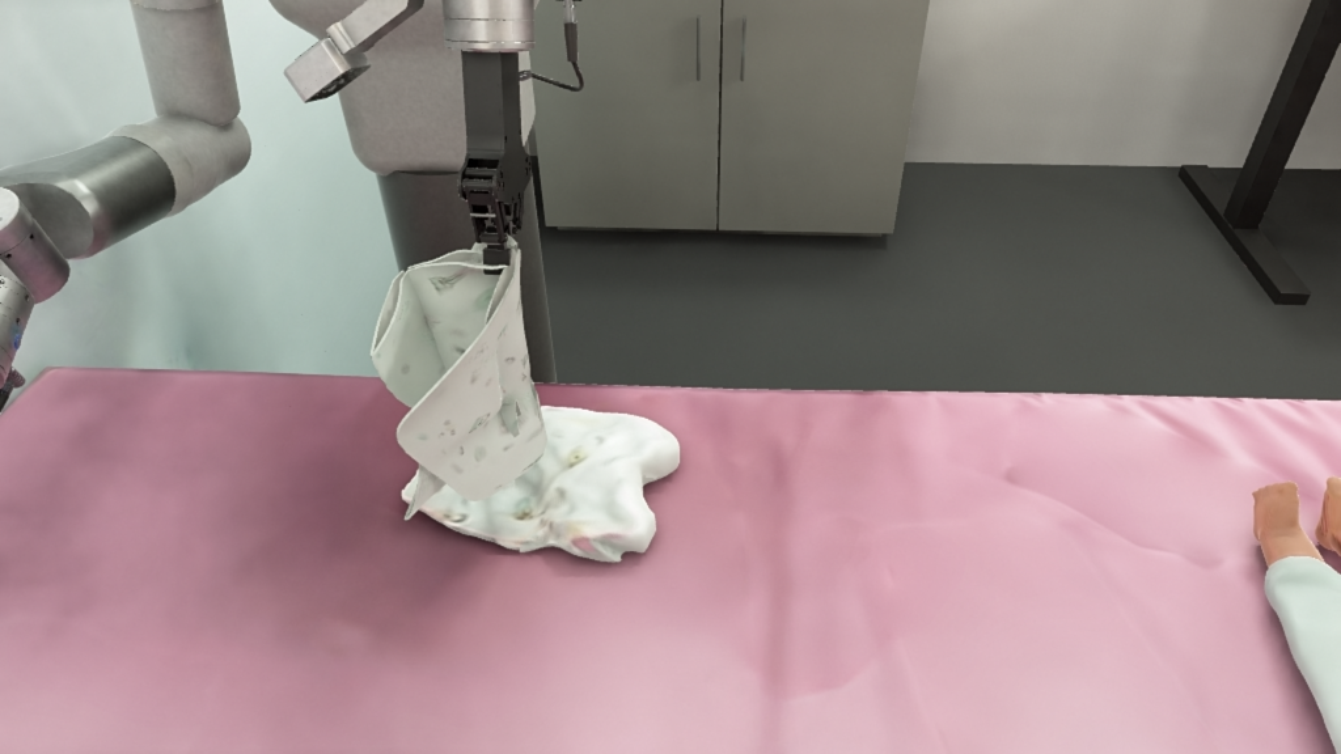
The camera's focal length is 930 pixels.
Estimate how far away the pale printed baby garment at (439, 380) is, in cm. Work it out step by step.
Physical size ≈ 10.1 cm
Edges: (389, 391), (528, 362)
Size in the image = √((528 − 389)² + (391 − 362)²) = 142 px
Depth = focal length × physical size ÷ size in the image = 930 × 10.1 ÷ 142 = 66.1 cm
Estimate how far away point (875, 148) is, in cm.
222.8
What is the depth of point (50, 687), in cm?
65.8
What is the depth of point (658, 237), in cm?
246.2
